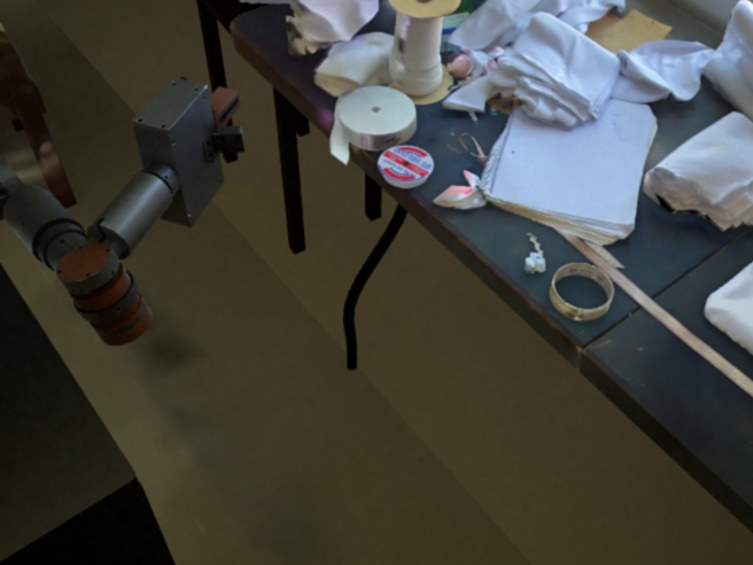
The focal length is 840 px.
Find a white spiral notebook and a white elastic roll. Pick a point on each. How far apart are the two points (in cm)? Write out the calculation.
White spiral notebook: pixel (557, 169), depth: about 125.3 cm
White elastic roll: pixel (389, 129), depth: about 126.5 cm
Difference across the image: about 25.7 cm
Depth difference = 126.5 - 125.3 = 1.2 cm
Total distance = sqrt(difference across the image^2 + depth difference^2) = sqrt(25.7^2 + 1.2^2) = 25.7 cm
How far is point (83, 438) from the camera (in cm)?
35.5
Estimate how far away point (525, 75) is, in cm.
135.1
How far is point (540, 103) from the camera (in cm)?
131.6
